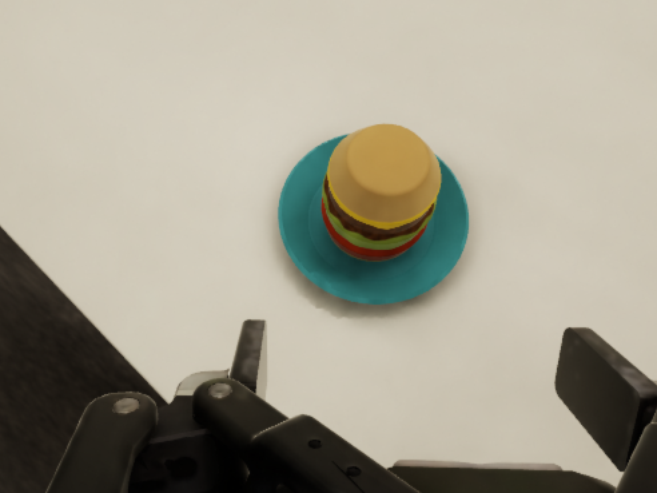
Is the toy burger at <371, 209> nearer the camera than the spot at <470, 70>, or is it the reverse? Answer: The toy burger at <371, 209> is the nearer one.
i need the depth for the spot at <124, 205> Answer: The spot at <124, 205> sits about 287 millimetres away.
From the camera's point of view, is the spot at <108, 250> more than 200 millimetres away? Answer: Yes.
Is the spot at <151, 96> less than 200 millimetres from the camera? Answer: No.
